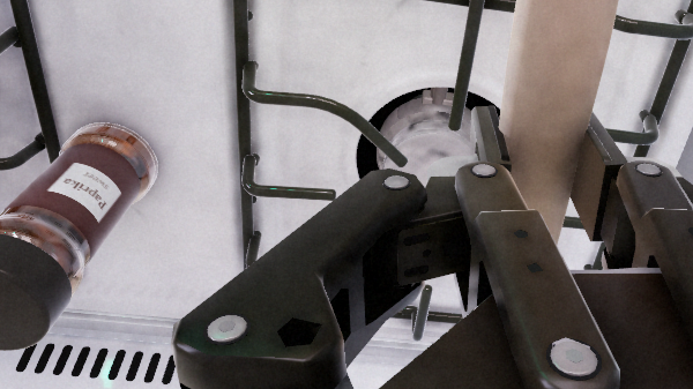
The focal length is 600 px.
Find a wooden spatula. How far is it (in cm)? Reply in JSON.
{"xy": [563, 24], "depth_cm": 13.2}
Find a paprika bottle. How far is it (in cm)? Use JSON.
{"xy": [44, 217], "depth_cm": 26.4}
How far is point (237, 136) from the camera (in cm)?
34.0
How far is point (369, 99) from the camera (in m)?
0.350
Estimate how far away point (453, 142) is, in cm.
35.0
